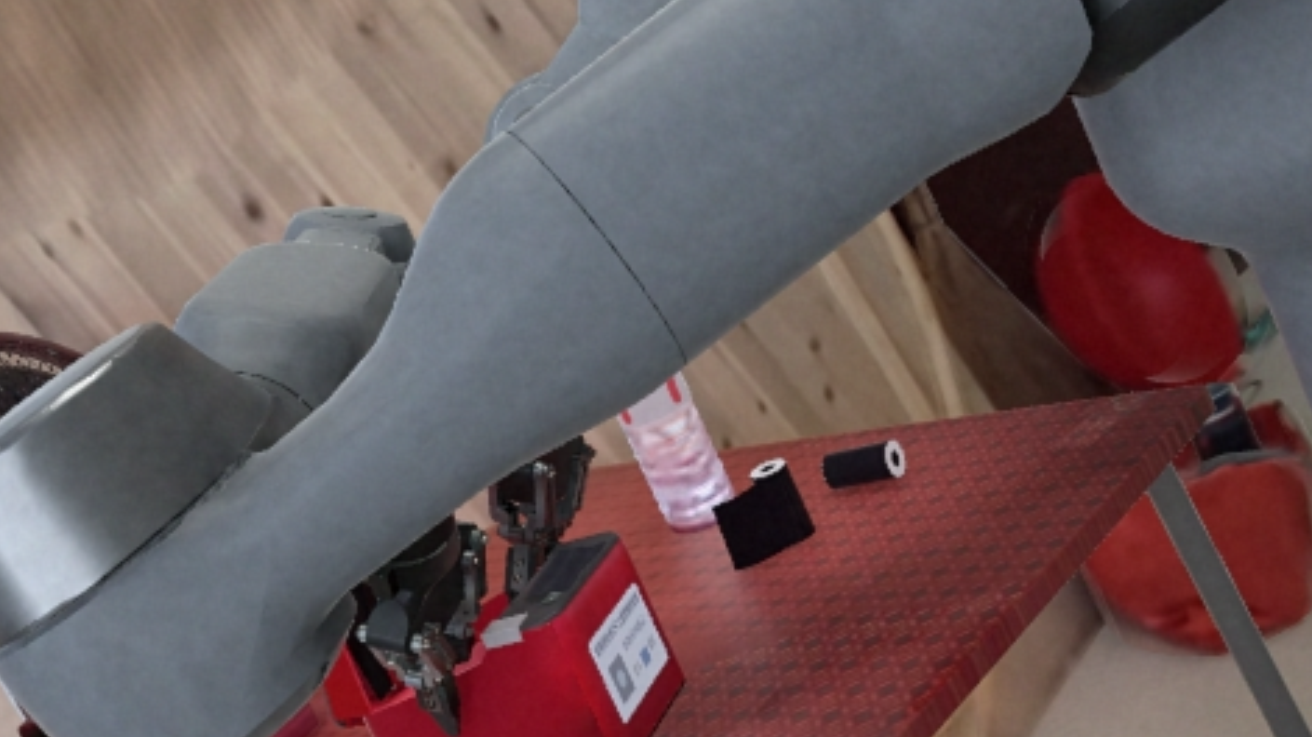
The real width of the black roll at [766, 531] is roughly 0.07 metres.
